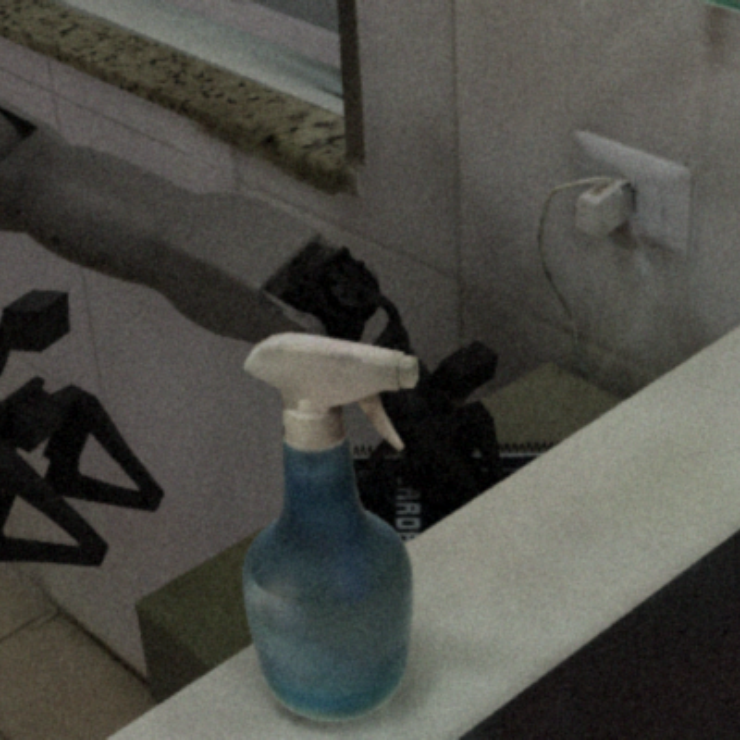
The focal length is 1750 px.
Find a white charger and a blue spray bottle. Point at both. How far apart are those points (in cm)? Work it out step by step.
White charger: at (602, 208), depth ≈ 141.6 cm
Blue spray bottle: at (359, 585), depth ≈ 95.5 cm
Difference in the image plane ≈ 33.8 cm
Depth difference = 141.6 − 95.5 = 46.1 cm
Total distance = √(difference in the image plane² + depth difference²) = √(33.8² + 46.1²) = 57.2 cm
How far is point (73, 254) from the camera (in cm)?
156.7
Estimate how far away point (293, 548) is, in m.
0.961
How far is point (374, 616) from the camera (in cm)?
95.9
